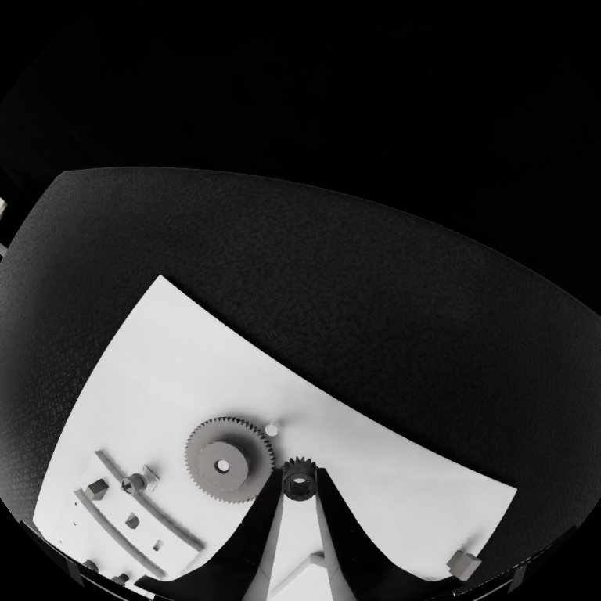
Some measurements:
the grey stepped cylinder at 131,486 camera range: 106 mm
the grey round disc at 227,443 distance from lens: 128 mm
camera distance difference the spot at 379,233 vs the small grey gear at 296,489: 118 mm
camera range to the spot at 305,437: 147 mm
Distance (the grey round disc at 227,443, the spot at 379,233): 207 mm
the spot at 175,259 range from camera: 208 mm
depth reading for the spot at 287,487: 90 mm
depth diff the spot at 490,290 - the spot at 170,389: 36 mm
